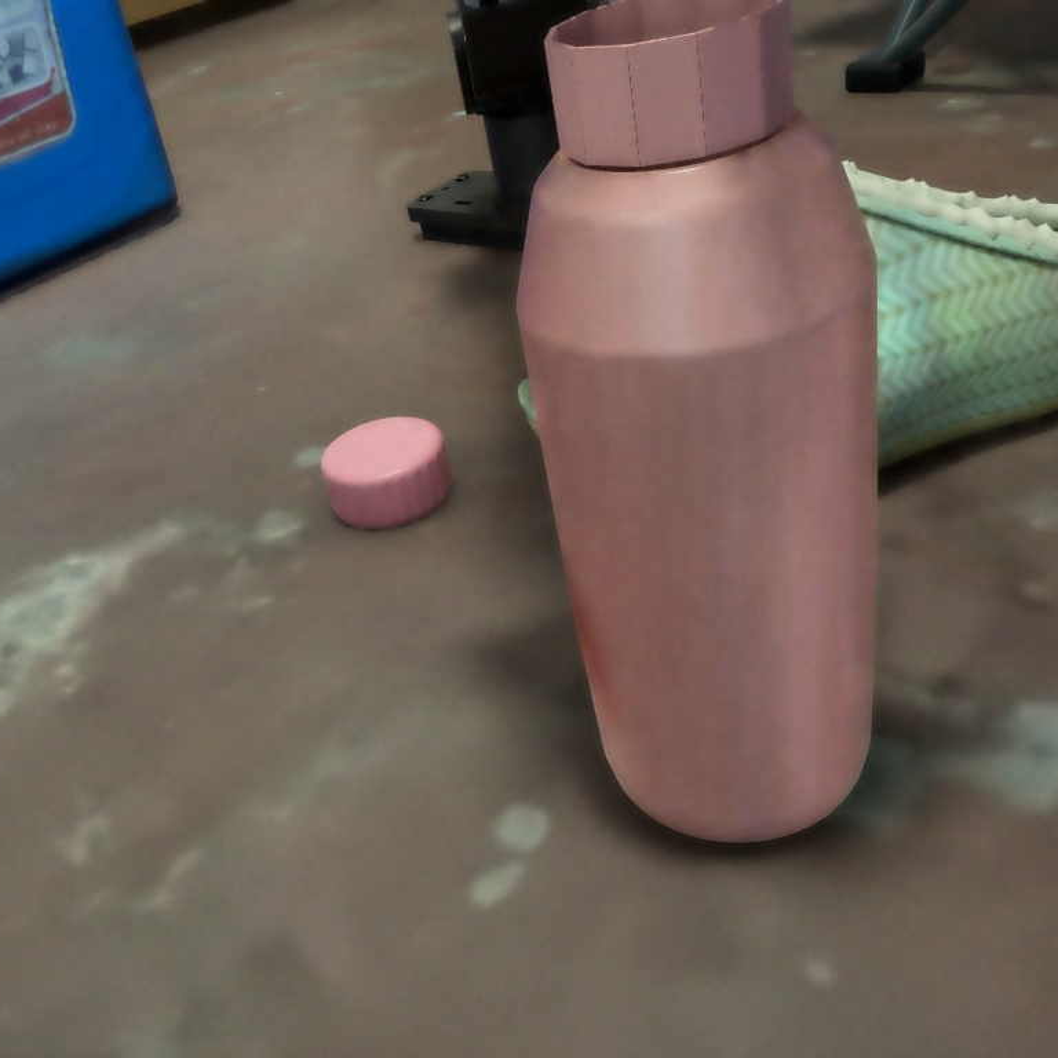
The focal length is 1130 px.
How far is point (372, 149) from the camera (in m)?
0.989
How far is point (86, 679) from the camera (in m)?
0.430
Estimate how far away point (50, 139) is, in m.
0.836
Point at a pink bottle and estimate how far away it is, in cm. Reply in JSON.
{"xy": [745, 728], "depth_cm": 27.5}
